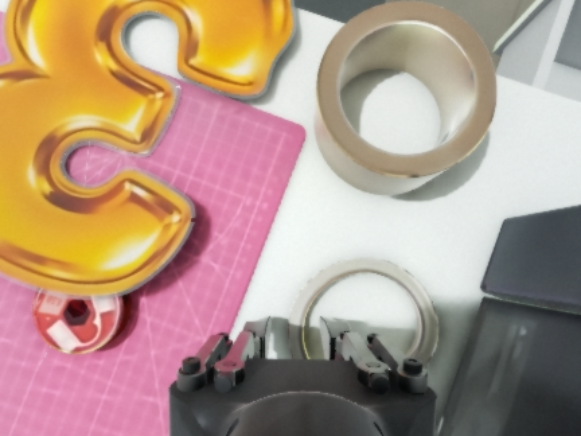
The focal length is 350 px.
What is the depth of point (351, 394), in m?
0.117
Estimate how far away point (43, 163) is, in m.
0.234
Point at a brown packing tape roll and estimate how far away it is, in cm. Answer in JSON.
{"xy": [424, 26], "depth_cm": 19.6}
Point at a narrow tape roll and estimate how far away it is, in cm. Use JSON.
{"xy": [307, 294], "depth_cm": 22.8}
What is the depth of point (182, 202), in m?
0.223
